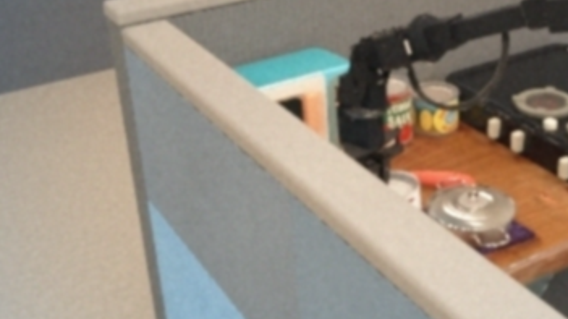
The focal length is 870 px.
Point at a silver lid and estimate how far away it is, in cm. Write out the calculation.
Pixel: (489, 204)
Edges: (432, 208), (514, 208)
Apparent span = 514 - 432 = 82 px
Real span: about 9.3 cm
Distance from the camera = focal length * real span / apparent span = 870 * 9.3 / 82 = 98.7 cm
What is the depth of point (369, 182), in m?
0.706
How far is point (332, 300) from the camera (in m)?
0.715
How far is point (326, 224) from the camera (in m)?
0.690
